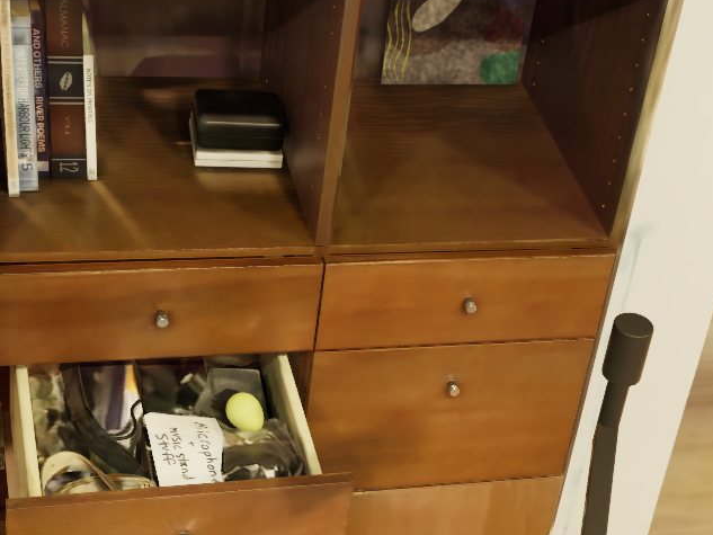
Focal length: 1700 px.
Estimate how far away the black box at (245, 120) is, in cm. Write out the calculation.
Actual span ~ 10.5 cm
Edge pixels: (193, 118), (284, 122)
Span in pixels = sqrt((284 - 193)**2 + (122 - 118)**2) = 91 px
Distance from the camera = focal length * actual span / span in pixels = 1700 * 10.5 / 91 = 196.2 cm
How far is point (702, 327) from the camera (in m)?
2.70
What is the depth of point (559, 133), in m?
2.17
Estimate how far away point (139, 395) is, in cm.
188.1
